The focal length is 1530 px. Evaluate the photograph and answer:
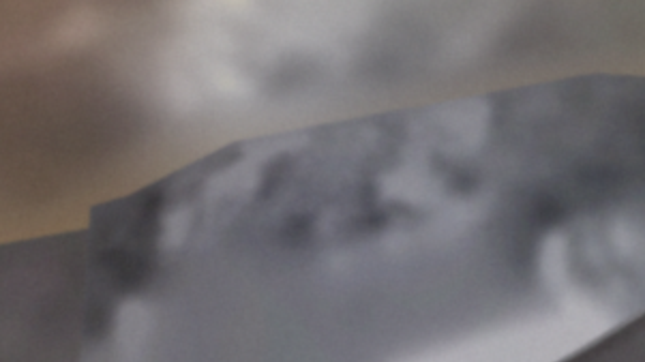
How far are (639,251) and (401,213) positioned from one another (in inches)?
3.88

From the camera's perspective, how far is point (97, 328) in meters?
0.618

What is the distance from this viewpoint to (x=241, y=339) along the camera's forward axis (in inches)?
23.56

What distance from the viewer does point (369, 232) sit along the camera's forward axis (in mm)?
614

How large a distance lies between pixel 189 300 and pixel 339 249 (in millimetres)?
63

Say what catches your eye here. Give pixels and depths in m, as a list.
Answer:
- translucent plastic bag [305,326]: 0.604 m

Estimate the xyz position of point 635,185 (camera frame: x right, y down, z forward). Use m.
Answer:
(0.128, 0.002, 0.621)

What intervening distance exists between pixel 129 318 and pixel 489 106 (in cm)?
16.9

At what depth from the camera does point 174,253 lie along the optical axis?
2.052 feet

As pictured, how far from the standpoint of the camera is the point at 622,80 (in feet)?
2.061

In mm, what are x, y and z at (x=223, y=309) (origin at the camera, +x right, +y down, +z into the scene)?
(-39, 51, 606)

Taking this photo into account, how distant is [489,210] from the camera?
620 millimetres

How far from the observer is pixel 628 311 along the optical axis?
61.5cm

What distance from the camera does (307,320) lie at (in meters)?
0.604
